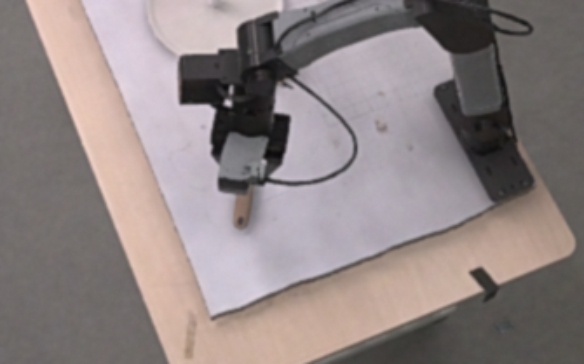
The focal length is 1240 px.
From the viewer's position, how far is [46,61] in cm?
258.4

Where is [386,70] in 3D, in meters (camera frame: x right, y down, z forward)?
(0.142, -0.168, 1.867)

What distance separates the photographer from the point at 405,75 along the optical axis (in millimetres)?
1864

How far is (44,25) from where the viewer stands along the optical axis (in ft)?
6.255

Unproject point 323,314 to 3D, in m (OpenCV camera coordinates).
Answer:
(0.043, 0.184, 1.731)

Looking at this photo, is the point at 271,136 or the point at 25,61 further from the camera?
the point at 25,61

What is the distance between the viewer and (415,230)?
5.786 ft

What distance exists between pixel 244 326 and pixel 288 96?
355 mm

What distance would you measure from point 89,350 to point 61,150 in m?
0.425

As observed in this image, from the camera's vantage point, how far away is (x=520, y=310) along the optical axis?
7.857 ft

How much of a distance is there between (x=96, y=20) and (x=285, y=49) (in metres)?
0.510

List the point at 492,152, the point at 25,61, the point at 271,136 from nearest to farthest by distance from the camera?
the point at 271,136 → the point at 492,152 → the point at 25,61

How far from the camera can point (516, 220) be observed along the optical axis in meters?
1.796

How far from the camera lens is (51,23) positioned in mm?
1908

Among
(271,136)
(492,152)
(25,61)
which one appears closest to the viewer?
(271,136)

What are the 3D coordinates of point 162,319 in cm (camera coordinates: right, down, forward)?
(-17.9, 19.1, 172.1)

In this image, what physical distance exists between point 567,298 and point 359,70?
0.794 meters

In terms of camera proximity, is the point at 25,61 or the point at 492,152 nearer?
the point at 492,152

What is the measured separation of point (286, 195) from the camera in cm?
177.9

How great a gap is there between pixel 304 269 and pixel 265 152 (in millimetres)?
188

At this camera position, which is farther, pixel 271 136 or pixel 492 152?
pixel 492 152

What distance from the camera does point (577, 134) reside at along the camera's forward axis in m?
2.552

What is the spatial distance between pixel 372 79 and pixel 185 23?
296 mm
